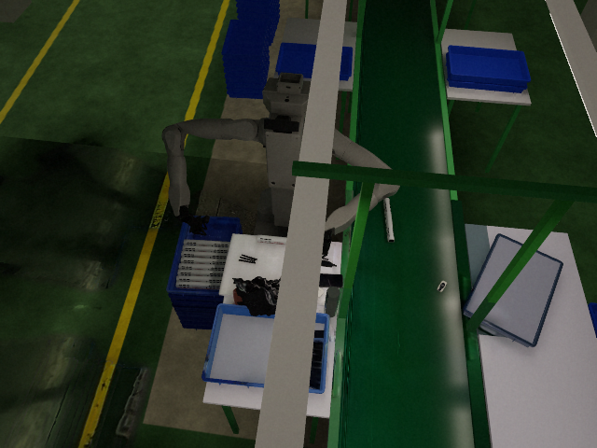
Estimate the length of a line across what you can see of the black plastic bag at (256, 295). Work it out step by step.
Actual size ≈ 19.0 cm
Edge pixels: (256, 277), (256, 316)
Size in the image = 316 - 277 = 39 px
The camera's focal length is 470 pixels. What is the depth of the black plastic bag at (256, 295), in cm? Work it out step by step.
Distance from the camera = focal length · actual size / size in the image = 470 · 19.0 / 39 = 229.0 cm
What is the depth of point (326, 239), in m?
2.440
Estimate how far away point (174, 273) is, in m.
2.829
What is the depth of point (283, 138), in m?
2.418
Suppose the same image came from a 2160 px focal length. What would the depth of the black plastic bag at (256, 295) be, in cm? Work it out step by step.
Distance from the camera = focal length · actual size / size in the image = 2160 · 19.0 / 39 = 1052.3 cm
